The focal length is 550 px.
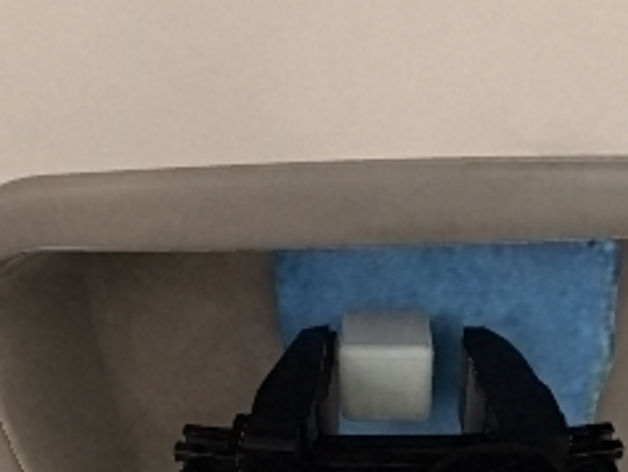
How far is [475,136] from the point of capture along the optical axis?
0.083 m

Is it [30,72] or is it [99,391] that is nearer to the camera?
[30,72]

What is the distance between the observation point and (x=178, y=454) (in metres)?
0.114

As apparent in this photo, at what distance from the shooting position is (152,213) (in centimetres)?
9.1

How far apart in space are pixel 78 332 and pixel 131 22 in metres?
0.111

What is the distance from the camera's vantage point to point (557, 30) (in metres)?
0.076

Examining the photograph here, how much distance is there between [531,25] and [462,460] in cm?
7.7

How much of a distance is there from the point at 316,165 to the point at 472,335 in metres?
0.077

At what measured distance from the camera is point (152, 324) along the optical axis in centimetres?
18.2

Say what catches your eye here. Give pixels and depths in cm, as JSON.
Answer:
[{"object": "cube", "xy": [401, 340], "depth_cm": 14.1}]

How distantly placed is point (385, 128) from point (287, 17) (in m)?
0.024

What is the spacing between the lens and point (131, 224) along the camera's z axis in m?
0.092

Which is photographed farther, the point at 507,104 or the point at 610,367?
the point at 610,367

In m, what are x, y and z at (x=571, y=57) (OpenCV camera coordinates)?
(0.040, -0.028, 0.077)

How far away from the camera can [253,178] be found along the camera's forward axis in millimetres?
87

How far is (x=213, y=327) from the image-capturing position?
0.586 ft

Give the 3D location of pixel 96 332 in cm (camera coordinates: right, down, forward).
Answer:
(-7.3, 3.3, 17.4)

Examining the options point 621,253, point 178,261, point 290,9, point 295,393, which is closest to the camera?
point 290,9
